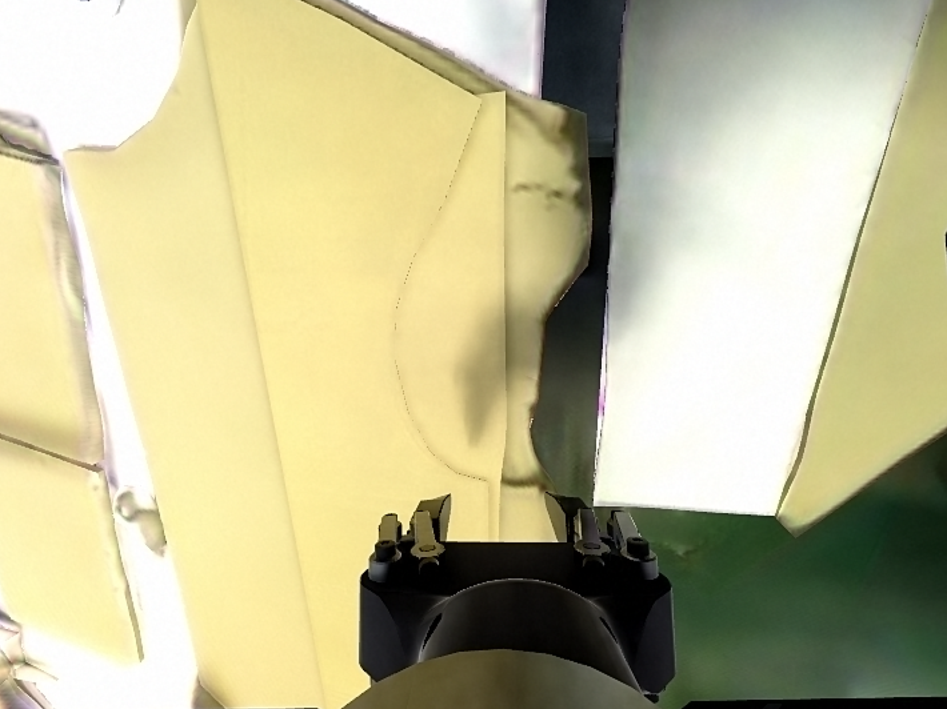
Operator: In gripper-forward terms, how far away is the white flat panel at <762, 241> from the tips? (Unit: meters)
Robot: 0.041 metres
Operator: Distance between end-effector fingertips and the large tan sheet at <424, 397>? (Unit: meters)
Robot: 0.080 metres
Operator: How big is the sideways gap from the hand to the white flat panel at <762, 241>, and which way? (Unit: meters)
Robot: 0.195 metres to the right
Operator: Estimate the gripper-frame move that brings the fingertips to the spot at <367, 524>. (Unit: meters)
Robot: 0.103 metres to the left, 0.045 metres down and 0.073 metres forward
